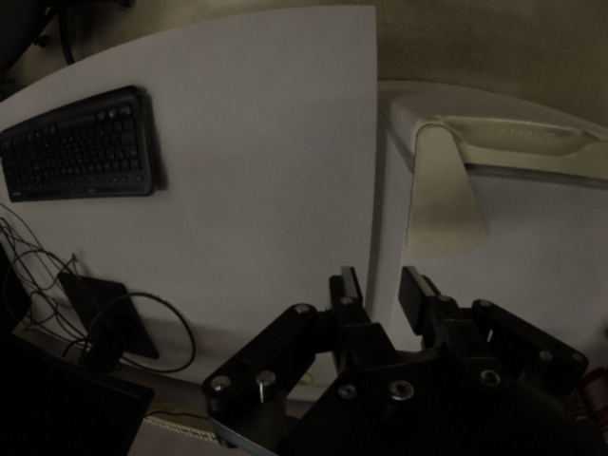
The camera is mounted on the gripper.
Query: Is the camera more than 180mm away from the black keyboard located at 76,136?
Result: Yes
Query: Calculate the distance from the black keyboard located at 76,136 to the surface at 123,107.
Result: Best guess: 112mm.
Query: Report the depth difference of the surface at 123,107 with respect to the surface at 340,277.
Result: Roughly 182mm farther from the camera.
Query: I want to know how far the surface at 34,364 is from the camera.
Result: Estimated at 390mm.
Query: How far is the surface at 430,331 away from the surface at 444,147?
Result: roughly 139mm
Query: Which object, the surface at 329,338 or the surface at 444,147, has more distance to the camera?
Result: It would be the surface at 444,147.
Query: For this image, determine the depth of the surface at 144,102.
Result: Roughly 338mm.
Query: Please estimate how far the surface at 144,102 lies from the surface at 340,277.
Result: I get 352mm.
